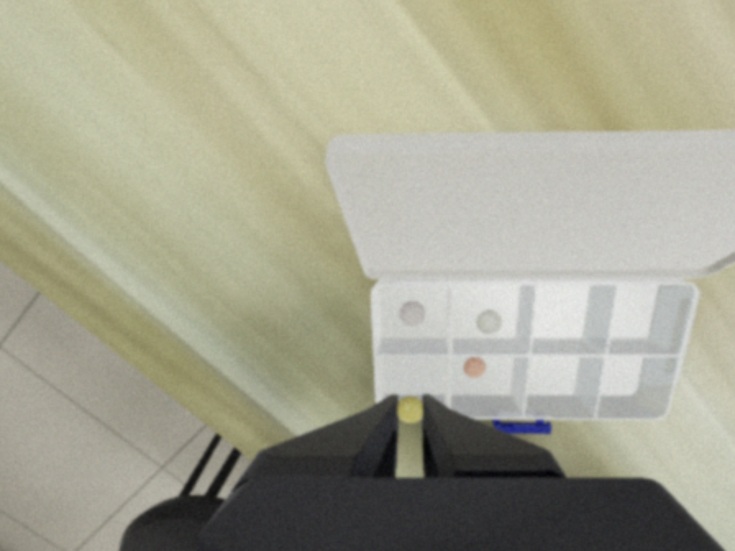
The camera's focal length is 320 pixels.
**Question:** what's the real distance the point at 366,282 to the plastic compartment box located at 607,202
A: 1 inch B: 2 inches C: 4 inches D: 7 inches
**Answer:** C: 4 inches

**Question:** What's the camera depth reading for the plastic compartment box located at 607,202?
A: 3 inches B: 7 inches
**Answer:** A: 3 inches

**Question:** I need to know: is the point at 140,384 nearer the camera than the point at 422,92 is?
A: Yes B: No
**Answer:** B: No

**Question:** Hey, which is nearer the camera, the point at 583,445 or the point at 711,281?
A: the point at 583,445 B: the point at 711,281
**Answer:** B: the point at 711,281

